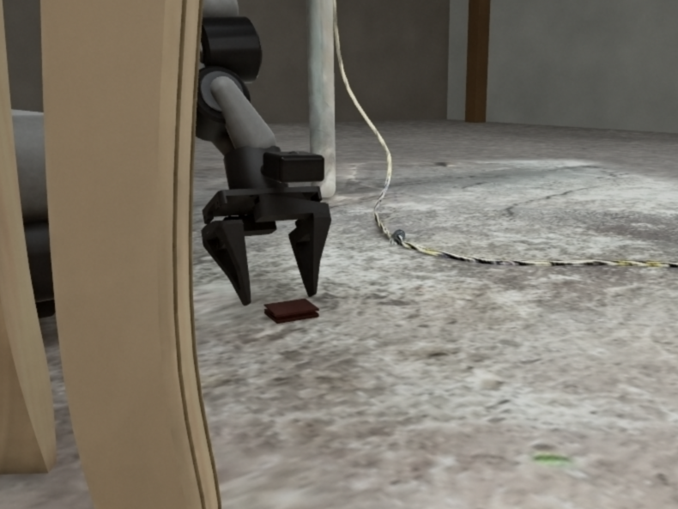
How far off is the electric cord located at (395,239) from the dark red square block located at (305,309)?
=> 351 mm
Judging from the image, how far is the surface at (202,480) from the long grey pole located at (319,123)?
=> 1150 mm
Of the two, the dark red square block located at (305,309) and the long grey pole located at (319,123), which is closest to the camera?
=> the dark red square block
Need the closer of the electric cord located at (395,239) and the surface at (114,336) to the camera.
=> the surface at (114,336)
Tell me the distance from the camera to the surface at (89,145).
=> 241 mm
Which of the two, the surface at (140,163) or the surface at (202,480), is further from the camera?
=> the surface at (202,480)
